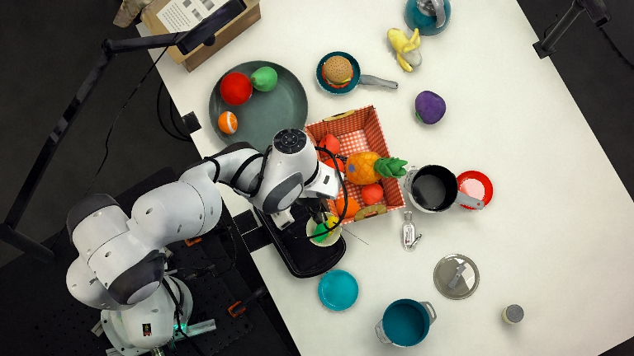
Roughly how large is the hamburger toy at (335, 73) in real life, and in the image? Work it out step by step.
Real size ≈ 8.1 cm
Edge pixels: (326, 83), (349, 61)
Apparent size = √((349 − 326)² + (83 − 61)²) = 32 px
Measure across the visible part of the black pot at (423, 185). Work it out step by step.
Real size ≈ 10.9 cm
Edge pixels: (442, 166), (444, 210)
Apparent size = √((444 − 442)² + (210 − 166)²) = 44 px
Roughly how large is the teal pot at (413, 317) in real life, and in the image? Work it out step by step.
Real size ≈ 11.9 cm
Edge pixels: (385, 310), (426, 335)
Apparent size = √((426 − 385)² + (335 − 310)²) = 48 px
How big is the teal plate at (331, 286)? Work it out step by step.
Real size ≈ 10.0 cm
Edge pixels: (338, 269), (338, 310)
Apparent size = 310 − 269 = 41 px
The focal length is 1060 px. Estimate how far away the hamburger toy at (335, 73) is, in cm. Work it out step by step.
Distance from the camera = focal length × real size ÷ apparent size = 1060 × 8.1 ÷ 32 = 268.3 cm
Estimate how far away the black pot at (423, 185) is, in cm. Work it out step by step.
Distance from the camera = focal length × real size ÷ apparent size = 1060 × 10.9 ÷ 44 = 262.6 cm
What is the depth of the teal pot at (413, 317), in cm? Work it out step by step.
Distance from the camera = focal length × real size ÷ apparent size = 1060 × 11.9 ÷ 48 = 262.8 cm
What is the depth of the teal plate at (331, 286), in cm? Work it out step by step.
Distance from the camera = focal length × real size ÷ apparent size = 1060 × 10.0 ÷ 41 = 258.5 cm
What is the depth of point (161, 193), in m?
1.938
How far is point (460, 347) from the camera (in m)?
2.572
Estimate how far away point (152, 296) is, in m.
2.211
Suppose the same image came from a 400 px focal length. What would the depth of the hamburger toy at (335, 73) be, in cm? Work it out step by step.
Distance from the camera = focal length × real size ÷ apparent size = 400 × 8.1 ÷ 32 = 101.2 cm
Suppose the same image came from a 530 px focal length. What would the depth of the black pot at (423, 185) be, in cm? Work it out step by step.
Distance from the camera = focal length × real size ÷ apparent size = 530 × 10.9 ÷ 44 = 131.3 cm
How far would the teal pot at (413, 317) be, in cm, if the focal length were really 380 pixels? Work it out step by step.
Distance from the camera = focal length × real size ÷ apparent size = 380 × 11.9 ÷ 48 = 94.2 cm
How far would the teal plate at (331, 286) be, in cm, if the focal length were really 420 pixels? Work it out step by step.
Distance from the camera = focal length × real size ÷ apparent size = 420 × 10.0 ÷ 41 = 102.4 cm
